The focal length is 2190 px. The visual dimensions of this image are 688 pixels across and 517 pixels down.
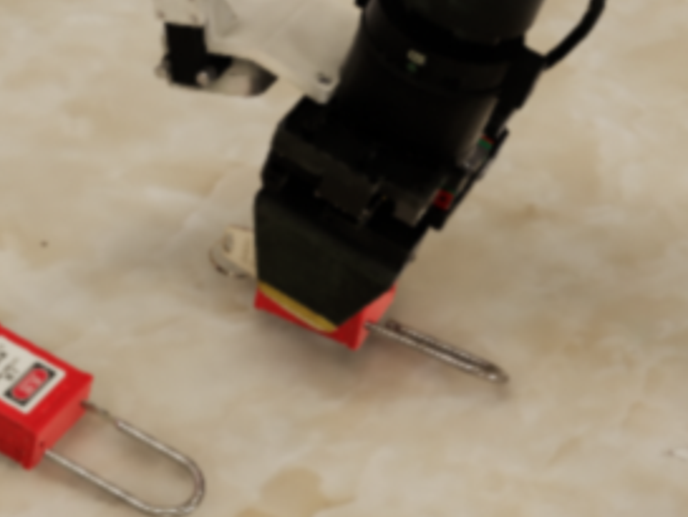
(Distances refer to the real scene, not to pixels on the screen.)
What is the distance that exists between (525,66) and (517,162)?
0.220 metres

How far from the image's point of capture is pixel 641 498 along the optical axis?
2.706 feet

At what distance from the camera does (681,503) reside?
826mm

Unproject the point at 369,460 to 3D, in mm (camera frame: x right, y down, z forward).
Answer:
(9, 75, 820)

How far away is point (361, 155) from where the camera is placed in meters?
0.777

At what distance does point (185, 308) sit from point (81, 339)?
46 mm

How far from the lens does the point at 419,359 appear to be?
870mm

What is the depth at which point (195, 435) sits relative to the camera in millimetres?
817

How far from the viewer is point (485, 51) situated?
767 millimetres

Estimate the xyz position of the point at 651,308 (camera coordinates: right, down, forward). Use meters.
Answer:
(0.128, 0.021, 0.917)

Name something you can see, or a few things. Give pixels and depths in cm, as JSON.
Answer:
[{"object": "red padlock", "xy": [1, 379], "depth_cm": 79.1}]

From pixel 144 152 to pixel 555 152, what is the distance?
0.189 m

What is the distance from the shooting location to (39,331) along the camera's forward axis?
85.0 cm

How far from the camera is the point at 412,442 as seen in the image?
831 millimetres
